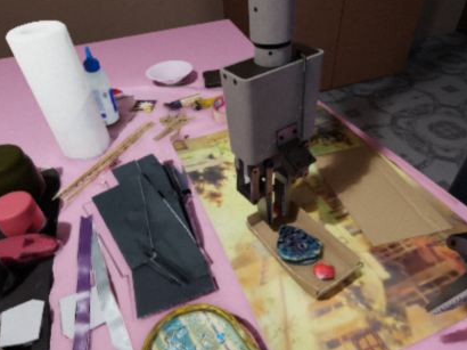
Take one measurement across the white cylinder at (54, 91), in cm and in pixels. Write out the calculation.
True size ≈ 8.7 cm
Opposite edges: (37, 100), (85, 76)
Size in pixels = √((85 - 37)² + (100 - 76)²) = 54 px
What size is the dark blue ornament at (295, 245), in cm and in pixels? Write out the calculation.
True size ≈ 5.6 cm
Opposite edges: (277, 242), (321, 251)
Size in pixels = √((321 - 277)² + (251 - 242)²) = 45 px
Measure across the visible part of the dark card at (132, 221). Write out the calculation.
True size ≈ 5.7 cm
Opposite edges: (110, 234), (146, 214)
Size in pixels = √((146 - 110)² + (234 - 214)²) = 41 px
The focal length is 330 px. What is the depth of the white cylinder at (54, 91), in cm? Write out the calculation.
Depth = focal length · true size / size in pixels = 330 · 8.7 / 54 = 53.2 cm
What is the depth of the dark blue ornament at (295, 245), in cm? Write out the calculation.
Depth = focal length · true size / size in pixels = 330 · 5.6 / 45 = 41.1 cm
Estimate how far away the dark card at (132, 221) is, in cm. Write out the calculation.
Depth = focal length · true size / size in pixels = 330 · 5.7 / 41 = 45.9 cm
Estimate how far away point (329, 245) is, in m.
0.433
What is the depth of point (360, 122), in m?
1.902
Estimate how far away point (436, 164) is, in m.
1.597
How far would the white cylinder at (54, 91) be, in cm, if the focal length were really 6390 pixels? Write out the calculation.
Depth = focal length · true size / size in pixels = 6390 · 8.7 / 54 = 1029.5 cm
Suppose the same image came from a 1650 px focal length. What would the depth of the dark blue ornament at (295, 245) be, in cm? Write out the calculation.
Depth = focal length · true size / size in pixels = 1650 · 5.6 / 45 = 205.3 cm
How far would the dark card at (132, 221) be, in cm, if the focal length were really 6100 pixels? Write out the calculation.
Depth = focal length · true size / size in pixels = 6100 · 5.7 / 41 = 848.0 cm
